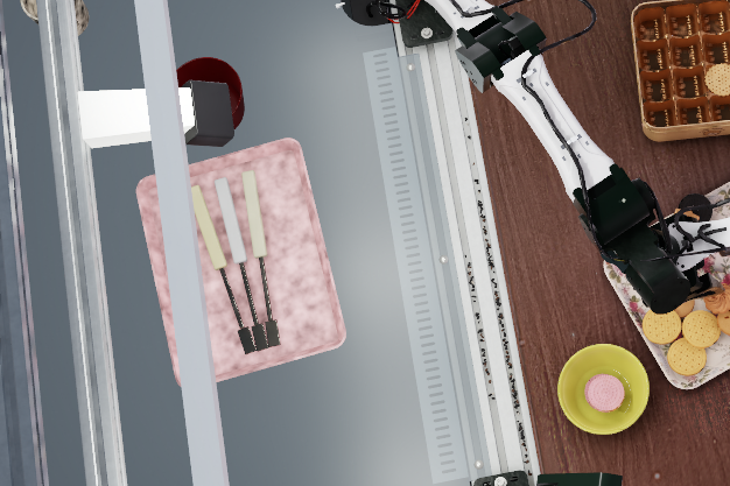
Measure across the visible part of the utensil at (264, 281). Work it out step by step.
True size ≈ 24.3 cm
Opposite edges: (248, 171), (274, 345)
Size in the image = √((274 - 248)² + (345 - 171)²) = 176 px
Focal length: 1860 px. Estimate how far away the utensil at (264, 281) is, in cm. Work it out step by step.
Depth = focal length · true size / size in the image = 1860 · 24.3 / 176 = 256.8 cm
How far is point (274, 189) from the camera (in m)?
2.510
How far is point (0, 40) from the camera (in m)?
1.578
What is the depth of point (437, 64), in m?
2.566
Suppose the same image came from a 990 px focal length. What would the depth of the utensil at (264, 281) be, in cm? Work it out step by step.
Depth = focal length · true size / size in the image = 990 · 24.3 / 176 = 136.7 cm
